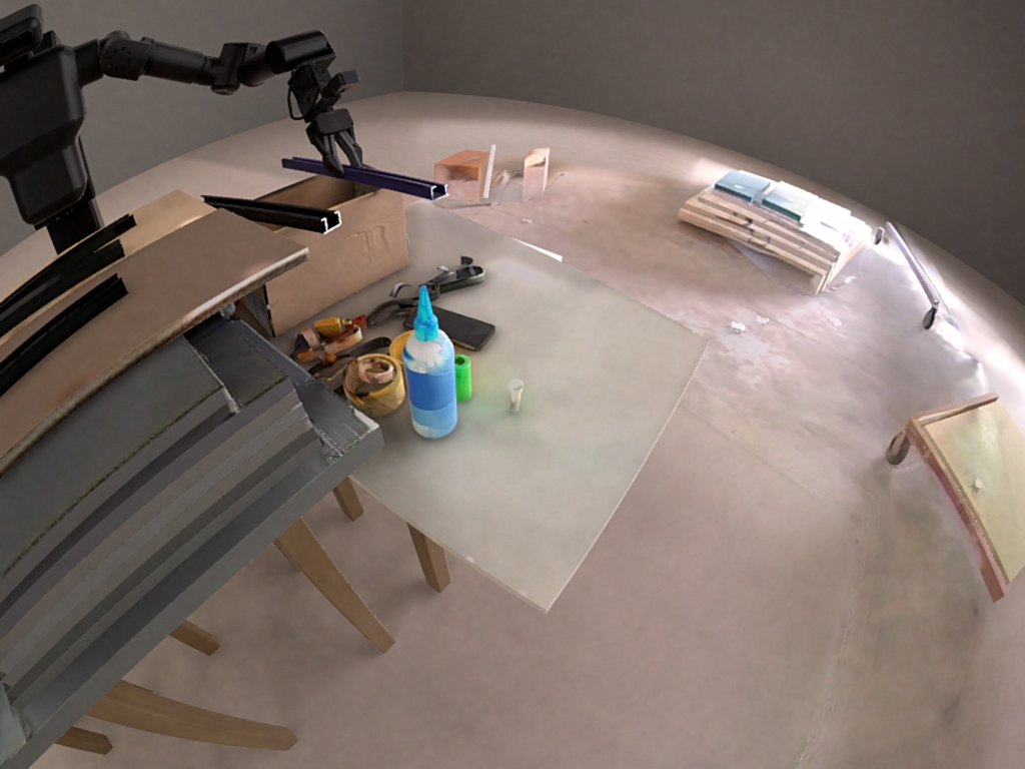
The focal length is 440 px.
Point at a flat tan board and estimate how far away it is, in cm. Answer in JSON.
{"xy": [152, 217], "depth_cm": 59.5}
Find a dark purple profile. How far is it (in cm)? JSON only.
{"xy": [389, 183], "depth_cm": 69.4}
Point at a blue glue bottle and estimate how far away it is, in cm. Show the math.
Location: (427, 390)
Endpoints: (406, 380), (455, 373)
Span in the image = √((455 − 406)² + (380 − 373)²) = 49 px
True span ≈ 5.9 cm
Distance = focal length × true span ÷ span in the image = 440 × 5.9 ÷ 49 = 53.0 cm
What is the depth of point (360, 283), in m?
0.819
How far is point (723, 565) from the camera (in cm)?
117.0
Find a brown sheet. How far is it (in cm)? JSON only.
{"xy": [168, 278], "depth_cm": 42.4}
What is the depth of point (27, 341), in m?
0.304
